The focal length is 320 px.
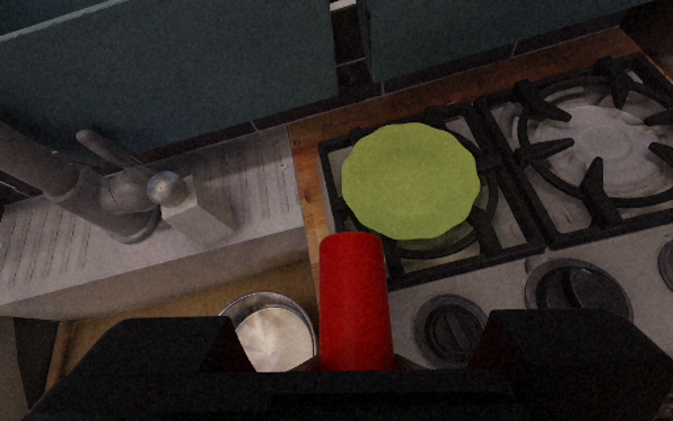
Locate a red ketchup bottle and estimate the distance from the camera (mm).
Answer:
(345, 282), 148 mm

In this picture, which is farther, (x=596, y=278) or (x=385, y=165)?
(x=385, y=165)

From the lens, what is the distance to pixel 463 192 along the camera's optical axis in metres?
0.221

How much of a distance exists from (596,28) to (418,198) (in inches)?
9.91

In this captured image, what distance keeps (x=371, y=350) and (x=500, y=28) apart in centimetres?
24.3

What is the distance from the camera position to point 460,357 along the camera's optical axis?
0.625 ft

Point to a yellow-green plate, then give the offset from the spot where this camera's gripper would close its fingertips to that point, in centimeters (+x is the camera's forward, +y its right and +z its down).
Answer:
[414,161], offset (8.9, 5.1, -11.0)

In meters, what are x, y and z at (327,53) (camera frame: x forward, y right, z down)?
(0.218, -0.006, -0.108)

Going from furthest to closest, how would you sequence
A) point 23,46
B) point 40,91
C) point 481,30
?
1. point 481,30
2. point 40,91
3. point 23,46

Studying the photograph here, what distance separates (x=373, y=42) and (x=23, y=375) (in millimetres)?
456

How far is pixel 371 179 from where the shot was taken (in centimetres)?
23.8

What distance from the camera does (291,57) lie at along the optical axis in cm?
21.4

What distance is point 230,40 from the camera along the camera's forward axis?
19.1cm

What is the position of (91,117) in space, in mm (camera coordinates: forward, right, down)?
(224, -173, -65)

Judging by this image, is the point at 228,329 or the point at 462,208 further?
the point at 462,208

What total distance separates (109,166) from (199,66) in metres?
0.193

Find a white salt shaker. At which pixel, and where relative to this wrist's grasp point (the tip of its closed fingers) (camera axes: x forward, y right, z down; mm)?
(193, 209), offset (83, -114, -73)

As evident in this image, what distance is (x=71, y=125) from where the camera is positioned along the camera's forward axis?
22.7 cm

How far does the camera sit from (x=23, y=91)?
0.627 ft

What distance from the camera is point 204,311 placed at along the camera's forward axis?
0.356 m

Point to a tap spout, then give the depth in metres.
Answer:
[44,162], 0.215 metres
